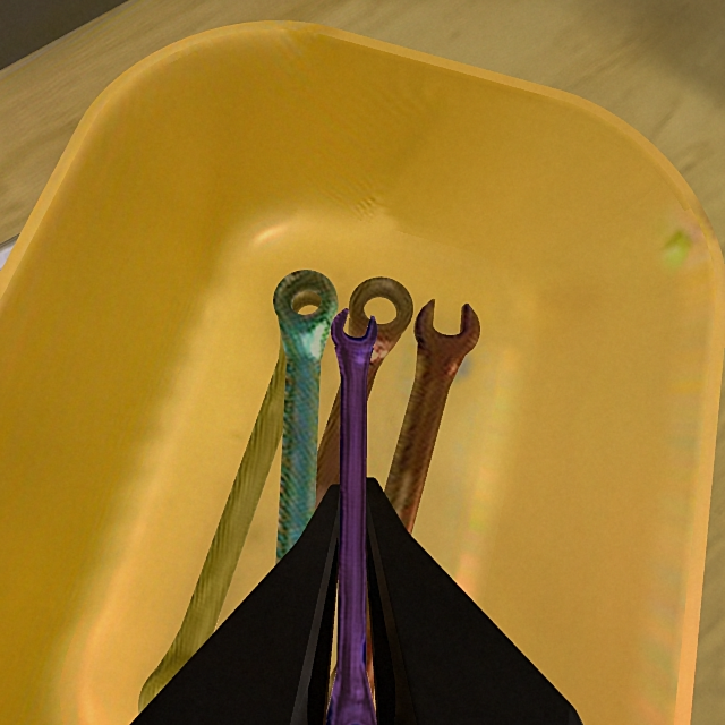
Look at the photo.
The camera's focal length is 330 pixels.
1. How far into the scene is the reddish-brown wrench at 426,386, counting from the camera? In centimeters, please. Return JSON.
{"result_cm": 13.5}
2. Pixel 340,625 is how far from the camera? In centimeters, please. Return JSON.
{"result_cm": 10.6}
3. Camera-to-pixel 505,523 range? In centimeters, please. Return JSON.
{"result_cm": 12.5}
4. Checking: how far is the reddish-brown wrench at 426,386 from the teal-green wrench at 303,363? In centimeters, please. Return JSON.
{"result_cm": 5.0}
5. Depth-wise, which is further back, pixel 440,295 or the teal-green wrench at 303,363? Return JSON.
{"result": "pixel 440,295"}
